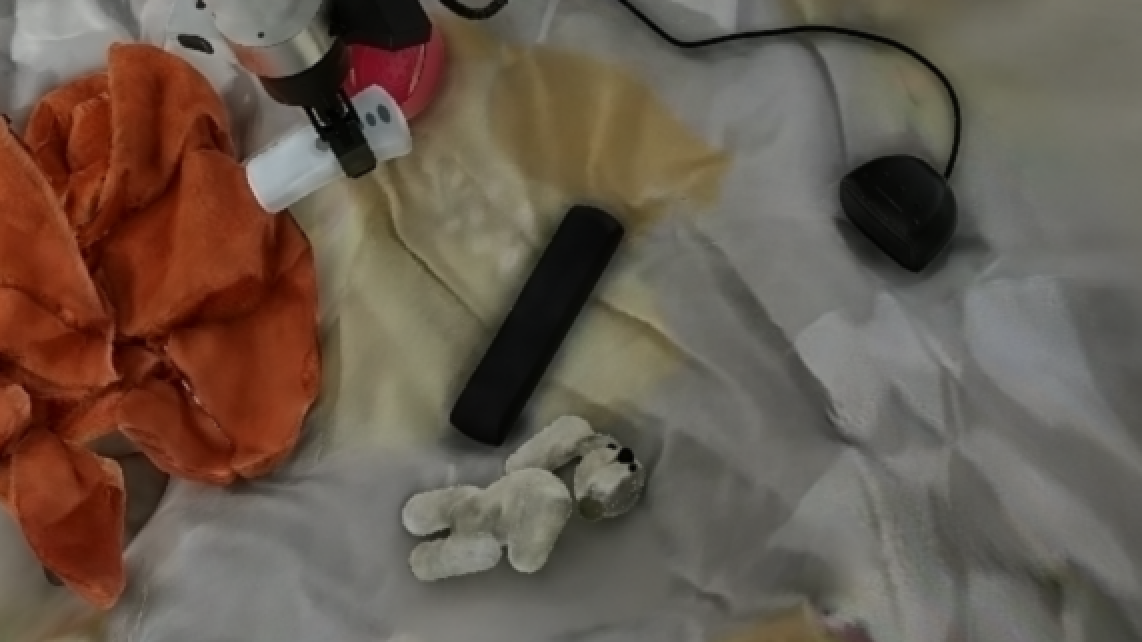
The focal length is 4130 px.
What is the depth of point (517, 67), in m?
3.392
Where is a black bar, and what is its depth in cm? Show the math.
Location: (577, 277)
Edges: (470, 438), (603, 210)
Apparent span = sqrt((603 - 470)^2 + (438 - 210)^2) = 264 px
Physical span ≈ 21.4 cm
Distance from the camera = focal length * physical span / apparent span = 4130 * 21.4 / 264 = 334.8 cm
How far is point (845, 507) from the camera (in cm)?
314.4
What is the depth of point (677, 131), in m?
3.369
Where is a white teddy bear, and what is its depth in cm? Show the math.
Location: (535, 497)
Edges: (412, 568), (629, 450)
Apparent span = sqrt((629 - 412)^2 + (568 - 450)^2) = 247 px
Physical span ≈ 19.5 cm
Distance from the camera = focal length * physical span / apparent span = 4130 * 19.5 / 247 = 326.1 cm
